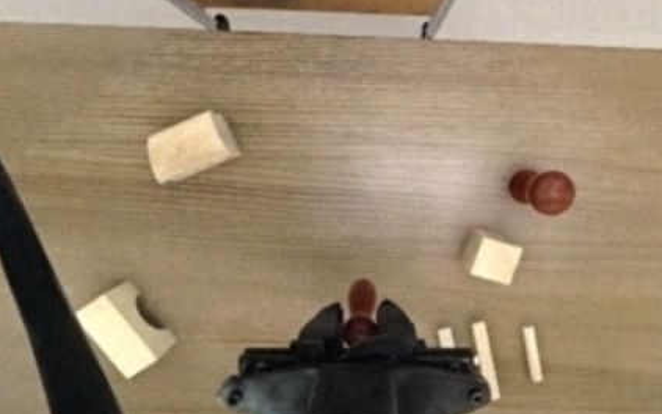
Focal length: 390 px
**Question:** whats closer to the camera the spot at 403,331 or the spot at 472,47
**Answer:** the spot at 403,331

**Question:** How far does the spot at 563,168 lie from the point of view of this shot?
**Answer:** 271 mm

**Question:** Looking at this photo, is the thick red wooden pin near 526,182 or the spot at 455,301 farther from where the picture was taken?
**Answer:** the spot at 455,301

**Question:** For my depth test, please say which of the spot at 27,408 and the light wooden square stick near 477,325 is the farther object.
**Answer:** the spot at 27,408

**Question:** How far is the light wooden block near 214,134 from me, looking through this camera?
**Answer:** 266 mm

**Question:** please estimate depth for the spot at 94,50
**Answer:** 297 mm

